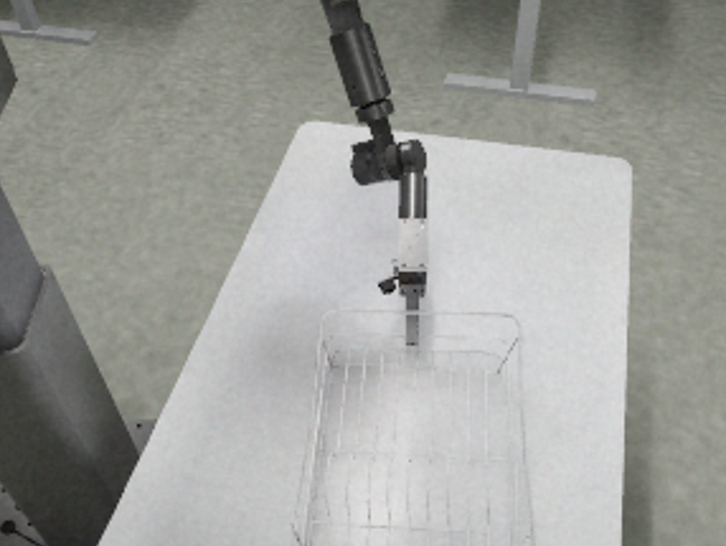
Q1. The spot at pixel (x=615, y=252) is how far from the camera?
A1. That's 1.44 m.

Q2. If you measured from the camera, how much farther would the spot at pixel (x=87, y=544) be than the spot at pixel (x=54, y=435)?
A2. Approximately 0.24 m.

Q3. Work out which of the spot at pixel (x=420, y=201) and the spot at pixel (x=49, y=438) is closer to the camera.
A3. Closer: the spot at pixel (x=49, y=438)

Q4. Quick one: depth of the spot at pixel (x=31, y=499)?
A4. Depth: 1.19 m.

Q5. How far is the spot at pixel (x=49, y=438) located from the spot at pixel (x=54, y=435)?
A5. I get 0.01 m.

Q6. How far from the camera would you say the spot at pixel (x=217, y=366) is?
A6. Its depth is about 1.29 m.

Q7. Could you work out the distance between the spot at pixel (x=87, y=544) and the spot at pixel (x=420, y=201)?
A7. About 0.79 m.

